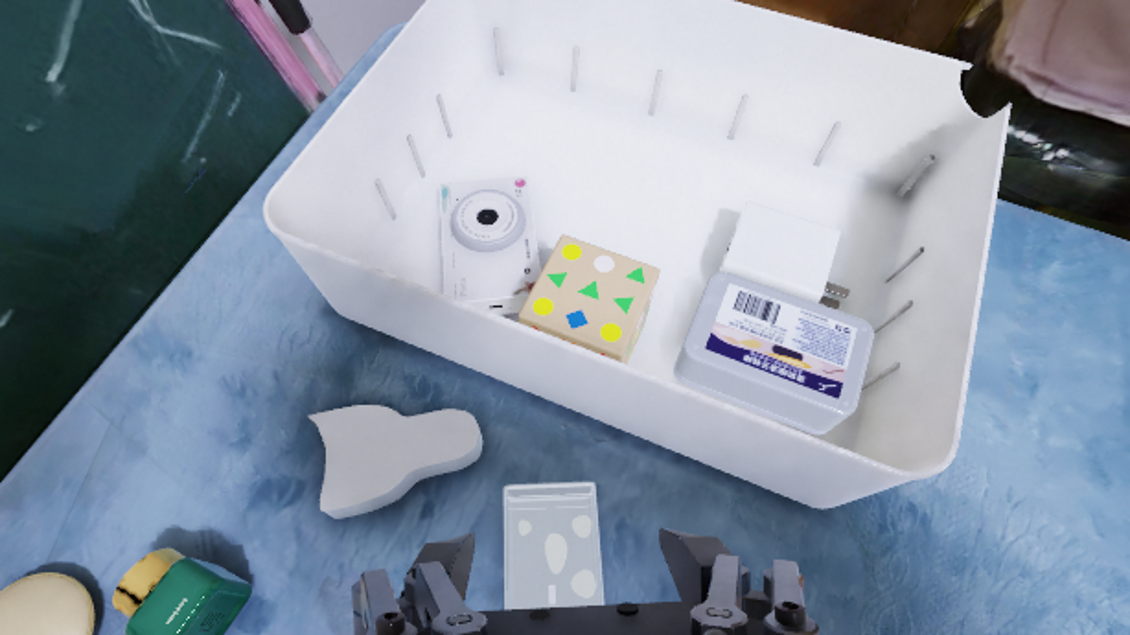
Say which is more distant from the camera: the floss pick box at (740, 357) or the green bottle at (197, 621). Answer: floss pick box
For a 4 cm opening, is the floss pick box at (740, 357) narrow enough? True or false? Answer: false
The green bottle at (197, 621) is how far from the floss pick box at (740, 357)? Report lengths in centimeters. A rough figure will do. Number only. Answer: 28
